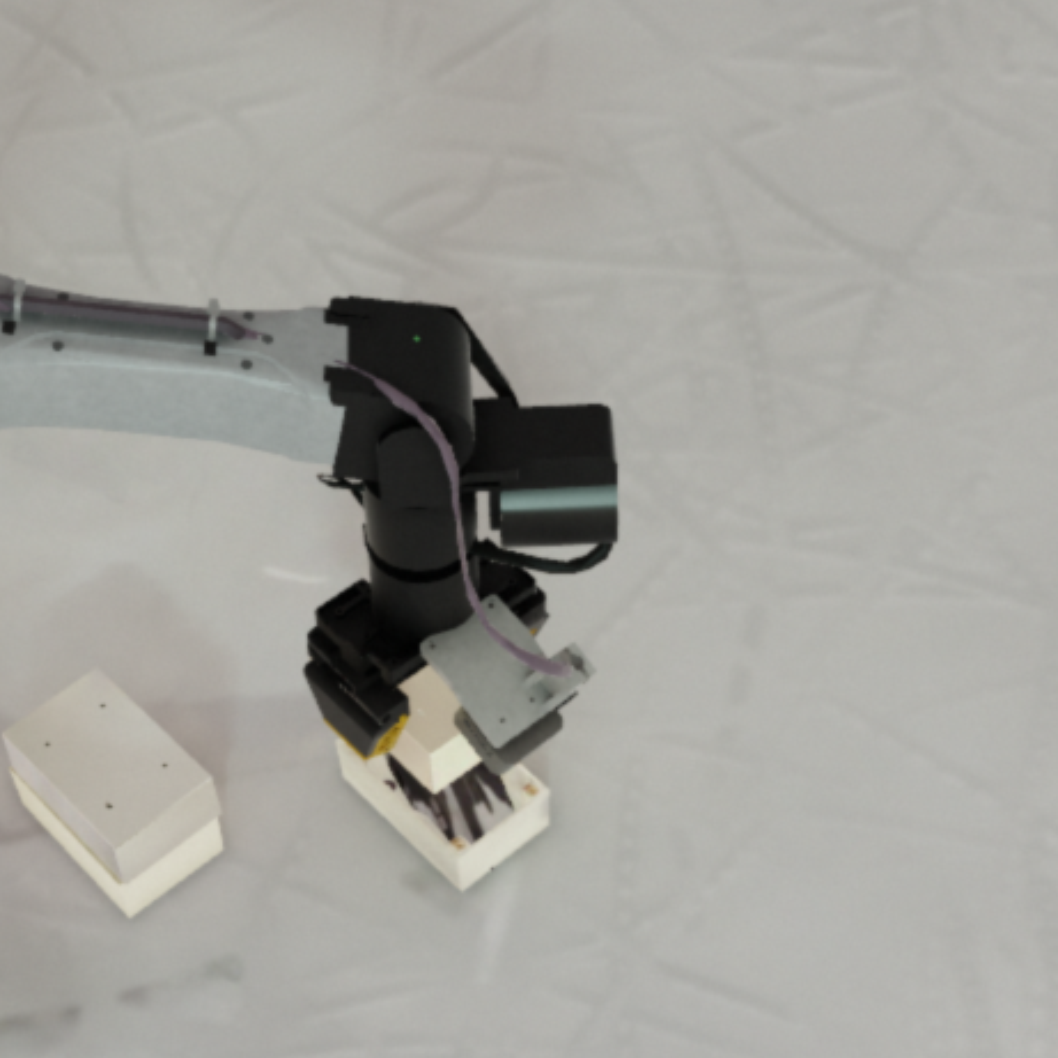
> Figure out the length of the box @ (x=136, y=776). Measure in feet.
0.4 feet
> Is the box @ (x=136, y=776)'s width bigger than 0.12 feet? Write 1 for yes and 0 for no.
1
